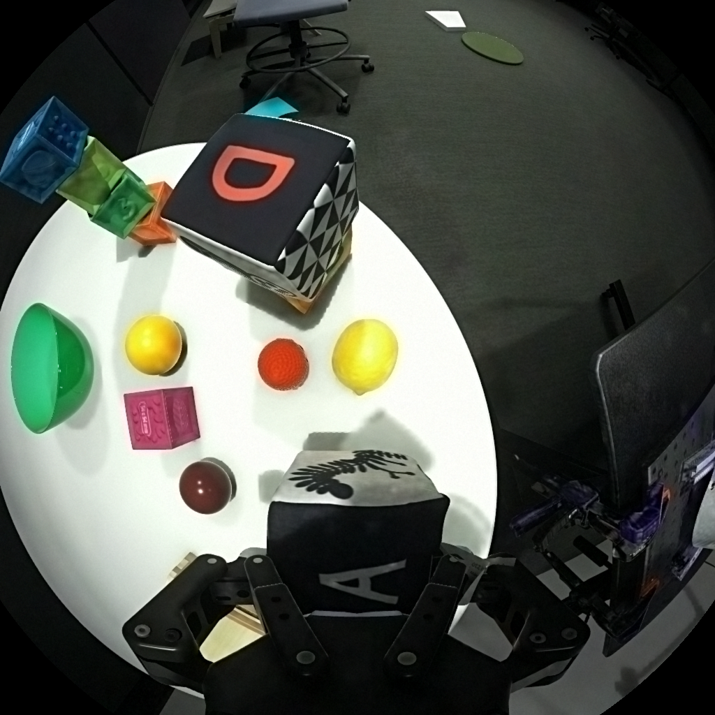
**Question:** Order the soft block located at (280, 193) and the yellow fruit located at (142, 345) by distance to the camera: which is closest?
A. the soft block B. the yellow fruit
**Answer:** A

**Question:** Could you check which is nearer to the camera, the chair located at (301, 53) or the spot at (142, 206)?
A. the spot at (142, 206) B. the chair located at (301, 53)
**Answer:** A

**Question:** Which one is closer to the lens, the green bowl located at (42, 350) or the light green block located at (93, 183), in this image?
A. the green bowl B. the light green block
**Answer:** B

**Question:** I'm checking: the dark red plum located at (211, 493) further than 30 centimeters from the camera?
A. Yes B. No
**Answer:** B

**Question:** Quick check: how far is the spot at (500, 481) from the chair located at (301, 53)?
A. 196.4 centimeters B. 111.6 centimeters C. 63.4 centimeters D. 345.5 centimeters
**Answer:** A

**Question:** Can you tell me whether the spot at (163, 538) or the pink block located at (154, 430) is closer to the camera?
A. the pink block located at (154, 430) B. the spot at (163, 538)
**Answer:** A

